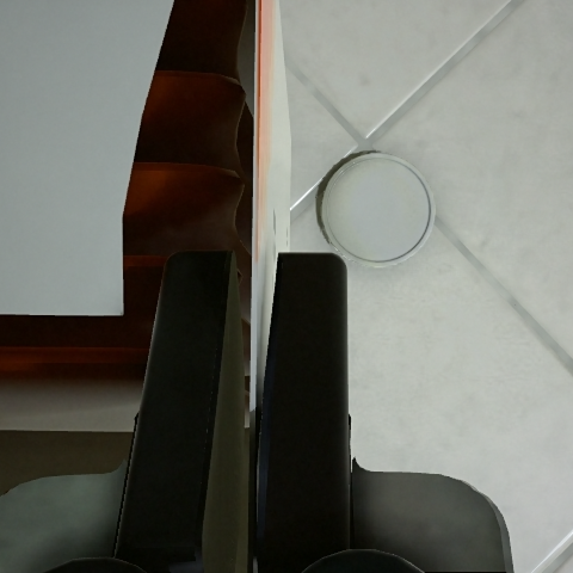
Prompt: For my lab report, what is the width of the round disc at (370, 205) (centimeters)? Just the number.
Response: 2.8

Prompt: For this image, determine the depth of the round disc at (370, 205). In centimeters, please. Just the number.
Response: 27.2

